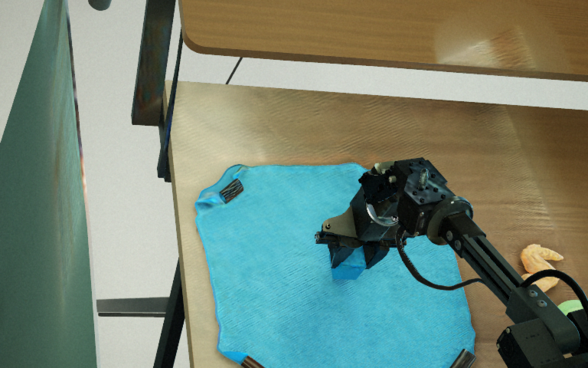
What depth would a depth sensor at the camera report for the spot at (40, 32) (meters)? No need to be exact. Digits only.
1.7
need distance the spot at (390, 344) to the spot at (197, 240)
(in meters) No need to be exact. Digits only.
0.2
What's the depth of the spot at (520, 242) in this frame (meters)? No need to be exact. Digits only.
1.6
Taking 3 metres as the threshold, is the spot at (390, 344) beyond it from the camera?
No.
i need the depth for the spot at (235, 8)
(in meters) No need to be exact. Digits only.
1.5
